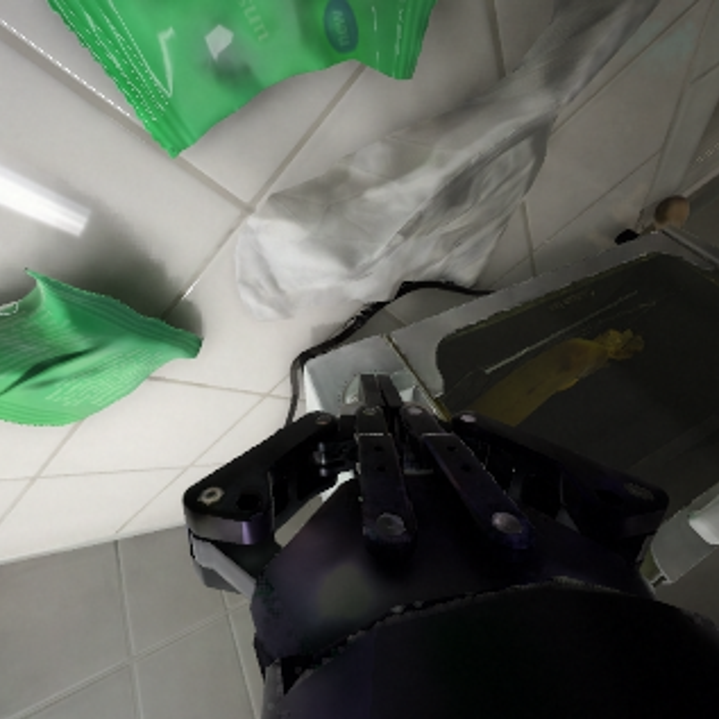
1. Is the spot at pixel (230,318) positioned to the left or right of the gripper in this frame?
Left.
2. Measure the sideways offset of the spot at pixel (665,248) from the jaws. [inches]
Right: 10.4 inches.
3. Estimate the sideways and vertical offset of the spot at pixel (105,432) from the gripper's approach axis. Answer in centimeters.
Left: 16.4 centimeters / down: 4.1 centimeters.
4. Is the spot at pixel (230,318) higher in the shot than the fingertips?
Yes.
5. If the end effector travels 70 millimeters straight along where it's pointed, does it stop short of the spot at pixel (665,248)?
Yes.
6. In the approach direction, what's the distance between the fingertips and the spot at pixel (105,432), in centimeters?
3.1 centimeters.
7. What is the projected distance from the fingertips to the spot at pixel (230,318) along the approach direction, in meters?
0.026 meters.
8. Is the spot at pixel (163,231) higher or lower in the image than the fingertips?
Higher.
